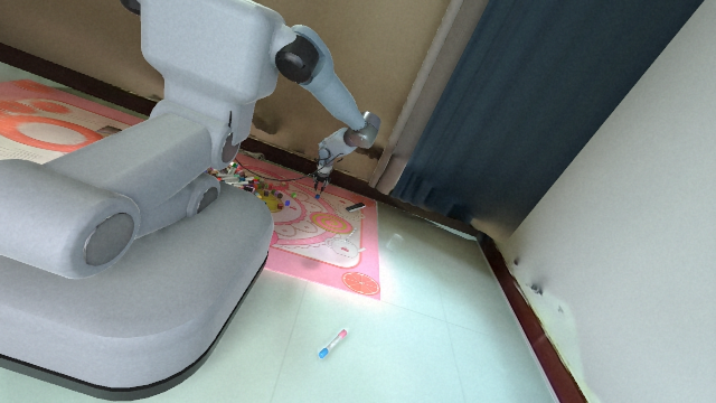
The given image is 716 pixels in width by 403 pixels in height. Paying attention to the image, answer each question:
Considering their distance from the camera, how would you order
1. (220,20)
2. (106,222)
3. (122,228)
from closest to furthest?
(106,222) → (122,228) → (220,20)

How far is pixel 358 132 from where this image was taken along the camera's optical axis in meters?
0.963

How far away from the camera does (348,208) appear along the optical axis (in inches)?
62.27

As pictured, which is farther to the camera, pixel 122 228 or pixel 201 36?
pixel 201 36

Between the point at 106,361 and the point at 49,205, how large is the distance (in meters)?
0.290

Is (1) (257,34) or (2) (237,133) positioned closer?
(1) (257,34)

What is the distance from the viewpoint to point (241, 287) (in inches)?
29.86

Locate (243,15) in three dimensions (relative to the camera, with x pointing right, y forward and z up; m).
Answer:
(-0.254, 0.625, 0.413)

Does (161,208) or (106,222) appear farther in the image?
(161,208)

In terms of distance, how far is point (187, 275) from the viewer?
0.619 metres

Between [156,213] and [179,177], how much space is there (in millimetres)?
94

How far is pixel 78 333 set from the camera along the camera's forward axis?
487mm

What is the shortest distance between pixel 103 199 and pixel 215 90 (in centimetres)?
37.8

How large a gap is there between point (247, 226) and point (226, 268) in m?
0.162

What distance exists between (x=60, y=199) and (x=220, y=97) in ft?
1.341

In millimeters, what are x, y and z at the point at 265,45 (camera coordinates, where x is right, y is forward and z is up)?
(-221, 675, 374)

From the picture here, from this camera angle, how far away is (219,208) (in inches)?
32.66

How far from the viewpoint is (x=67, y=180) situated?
0.474 metres

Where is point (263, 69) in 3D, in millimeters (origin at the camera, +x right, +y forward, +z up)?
(-238, 711, 331)

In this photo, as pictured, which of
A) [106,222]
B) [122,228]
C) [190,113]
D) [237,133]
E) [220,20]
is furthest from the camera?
[237,133]

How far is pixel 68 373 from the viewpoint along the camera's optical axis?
0.538 meters

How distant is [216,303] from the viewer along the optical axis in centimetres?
62.4

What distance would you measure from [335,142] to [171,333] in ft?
2.724
